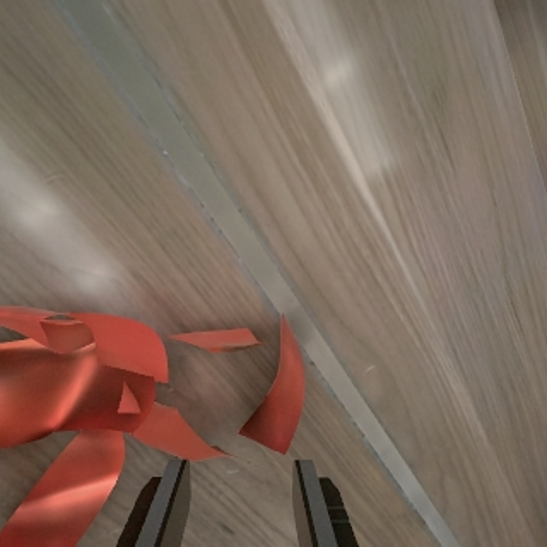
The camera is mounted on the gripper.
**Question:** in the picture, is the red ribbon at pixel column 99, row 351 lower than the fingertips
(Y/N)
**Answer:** N.

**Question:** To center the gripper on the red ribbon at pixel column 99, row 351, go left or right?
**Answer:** left

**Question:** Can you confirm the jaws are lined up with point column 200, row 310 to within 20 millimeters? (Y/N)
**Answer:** N.

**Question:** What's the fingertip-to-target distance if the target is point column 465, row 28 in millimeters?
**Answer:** 329

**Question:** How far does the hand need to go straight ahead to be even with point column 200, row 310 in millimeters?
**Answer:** 86

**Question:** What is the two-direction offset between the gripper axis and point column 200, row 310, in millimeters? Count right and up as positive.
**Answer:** (-30, 43)

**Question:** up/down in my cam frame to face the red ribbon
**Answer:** up

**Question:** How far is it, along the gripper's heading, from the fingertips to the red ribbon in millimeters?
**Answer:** 56

